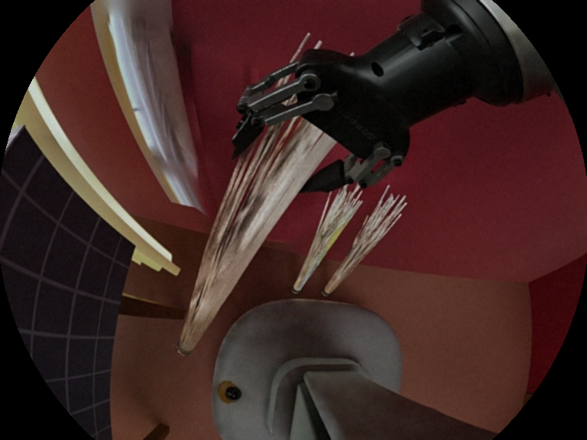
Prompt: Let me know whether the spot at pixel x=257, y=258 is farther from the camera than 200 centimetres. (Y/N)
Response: N

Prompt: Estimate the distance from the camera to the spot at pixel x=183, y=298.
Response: 65.5 centimetres

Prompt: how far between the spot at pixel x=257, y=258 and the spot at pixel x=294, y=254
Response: 15.2 centimetres

